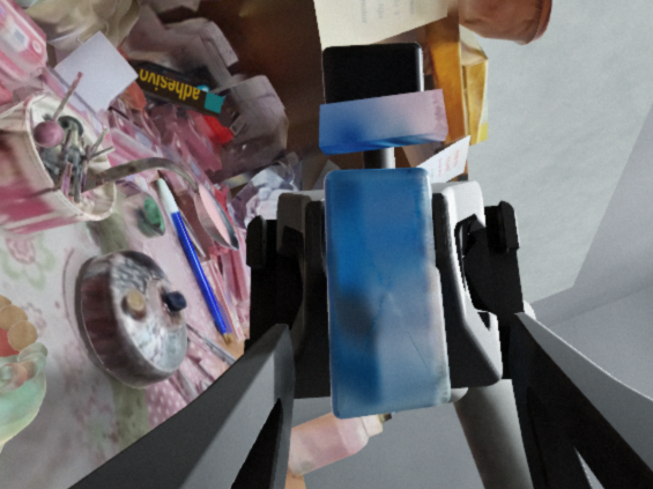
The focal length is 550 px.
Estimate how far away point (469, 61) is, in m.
0.382
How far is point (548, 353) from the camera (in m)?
0.091
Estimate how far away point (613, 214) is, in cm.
139.6
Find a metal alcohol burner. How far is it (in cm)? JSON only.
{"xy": [141, 309], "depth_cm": 32.3}
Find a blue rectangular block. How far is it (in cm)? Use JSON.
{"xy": [397, 340], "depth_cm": 11.3}
